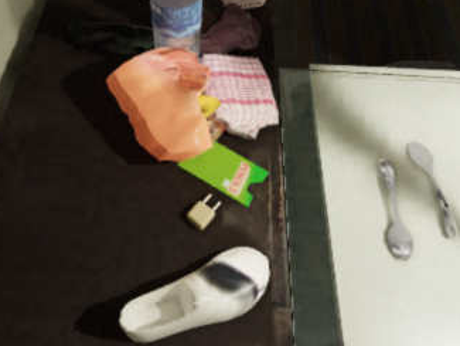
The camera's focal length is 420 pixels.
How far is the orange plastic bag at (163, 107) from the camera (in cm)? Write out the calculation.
Actual size ≈ 13.8 cm
Edges: (133, 124), (207, 84)
Size in the image = √((207 − 133)² + (124 − 84)²) = 84 px
Depth = focal length × actual size ÷ size in the image = 420 × 13.8 ÷ 84 = 69.0 cm
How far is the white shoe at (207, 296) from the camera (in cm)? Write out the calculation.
Actual size ≈ 20.7 cm
Edges: (129, 337), (268, 265)
Size in the image = √((268 − 129)² + (337 − 265)²) = 157 px
Depth = focal length × actual size ÷ size in the image = 420 × 20.7 ÷ 157 = 55.4 cm
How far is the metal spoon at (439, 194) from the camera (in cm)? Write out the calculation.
Actual size ≈ 17.5 cm
Edges: (414, 141), (458, 234)
Size in the image = √((458 − 414)² + (234 − 141)²) = 103 px
Depth = focal length × actual size ÷ size in the image = 420 × 17.5 ÷ 103 = 71.4 cm
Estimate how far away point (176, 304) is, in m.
0.58
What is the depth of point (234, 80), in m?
0.77
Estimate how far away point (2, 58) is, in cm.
86.8
